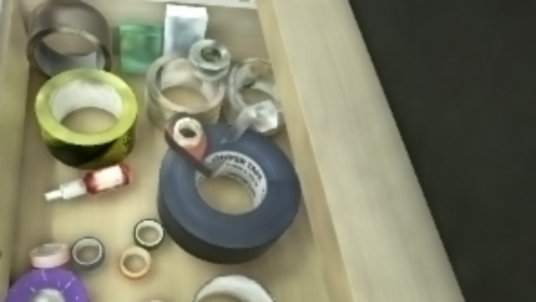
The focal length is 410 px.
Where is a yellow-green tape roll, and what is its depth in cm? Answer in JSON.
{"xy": [58, 143], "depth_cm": 43.9}
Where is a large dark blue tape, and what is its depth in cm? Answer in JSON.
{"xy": [259, 228], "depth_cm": 42.4}
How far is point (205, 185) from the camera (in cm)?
49.5
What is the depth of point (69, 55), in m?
0.547
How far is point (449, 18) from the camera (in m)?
0.303
